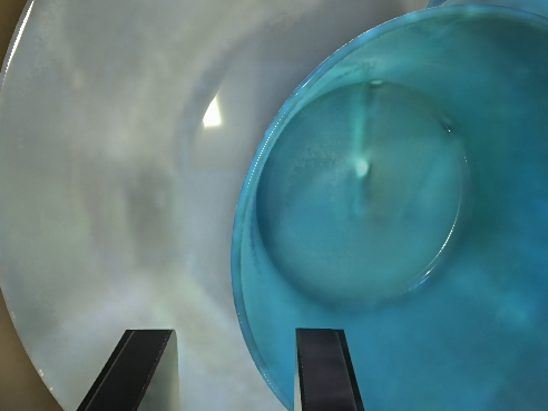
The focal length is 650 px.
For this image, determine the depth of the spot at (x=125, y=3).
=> Roughly 15.9 cm.
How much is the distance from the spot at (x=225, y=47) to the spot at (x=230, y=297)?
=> Roughly 7.3 cm.
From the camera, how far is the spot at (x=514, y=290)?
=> Roughly 17.4 cm.
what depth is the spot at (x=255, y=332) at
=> Roughly 12.9 cm.
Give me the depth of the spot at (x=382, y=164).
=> Roughly 18.8 cm.
